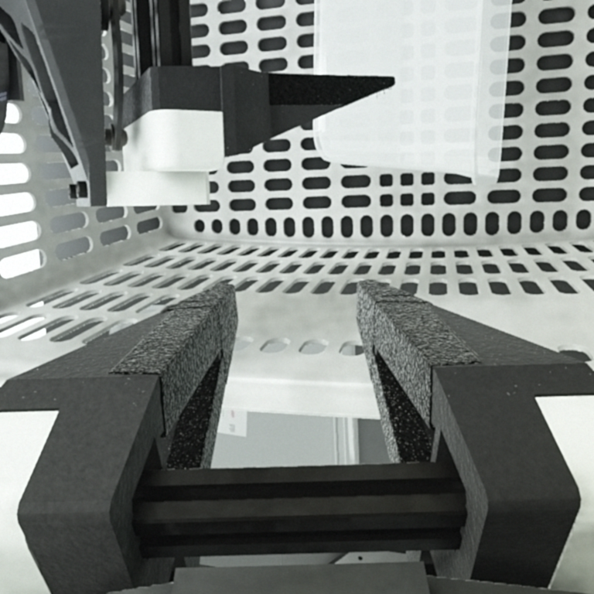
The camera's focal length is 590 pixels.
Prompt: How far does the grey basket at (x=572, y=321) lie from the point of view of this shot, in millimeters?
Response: Roughly 248 mm

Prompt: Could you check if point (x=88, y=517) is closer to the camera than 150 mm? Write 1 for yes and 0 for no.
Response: 1

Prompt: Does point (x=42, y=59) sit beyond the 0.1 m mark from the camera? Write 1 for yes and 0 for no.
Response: 1

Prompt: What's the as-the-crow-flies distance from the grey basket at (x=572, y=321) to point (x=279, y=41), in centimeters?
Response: Roughly 28.6 cm

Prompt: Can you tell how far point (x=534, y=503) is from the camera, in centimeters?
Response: Roughly 8.0 cm

